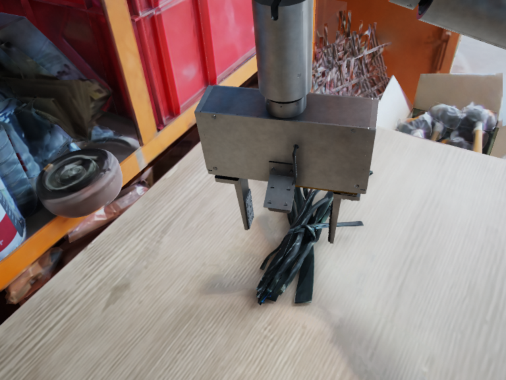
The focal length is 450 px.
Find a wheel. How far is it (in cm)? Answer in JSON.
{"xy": [92, 178], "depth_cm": 62.8}
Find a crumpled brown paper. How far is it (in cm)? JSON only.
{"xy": [68, 101], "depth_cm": 70.2}
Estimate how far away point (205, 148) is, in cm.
45.1
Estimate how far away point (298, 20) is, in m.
0.333
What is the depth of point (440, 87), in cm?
138.5
